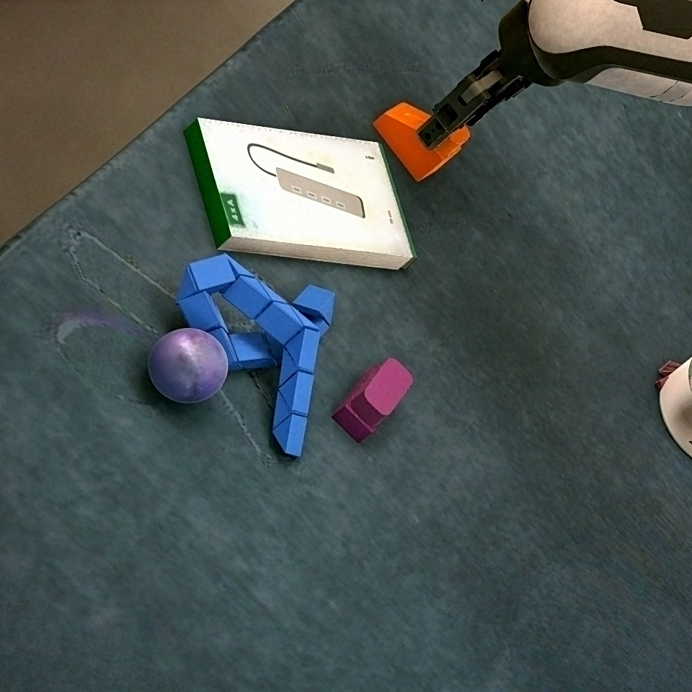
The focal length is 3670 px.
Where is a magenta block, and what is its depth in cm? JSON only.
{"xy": [369, 405], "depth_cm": 290.6}
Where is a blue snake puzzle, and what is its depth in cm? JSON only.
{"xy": [212, 274], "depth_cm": 283.8}
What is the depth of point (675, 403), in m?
3.173
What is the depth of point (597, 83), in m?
2.860
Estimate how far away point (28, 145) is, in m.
3.961
